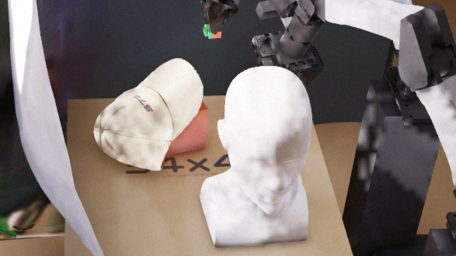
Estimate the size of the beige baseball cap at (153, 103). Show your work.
Actual span ≈ 24.4 cm
Edges: (118, 160), (182, 59)
Span in pixels = √((182 - 118)² + (160 - 59)²) = 120 px
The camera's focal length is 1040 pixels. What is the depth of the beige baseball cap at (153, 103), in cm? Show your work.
Distance from the camera = focal length × actual span / span in pixels = 1040 × 24.4 / 120 = 211.5 cm
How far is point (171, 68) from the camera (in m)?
2.079
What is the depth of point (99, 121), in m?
2.043
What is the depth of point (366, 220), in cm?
243.2
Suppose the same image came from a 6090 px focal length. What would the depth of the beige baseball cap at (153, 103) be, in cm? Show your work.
Distance from the camera = focal length × actual span / span in pixels = 6090 × 24.4 / 120 = 1238.3 cm
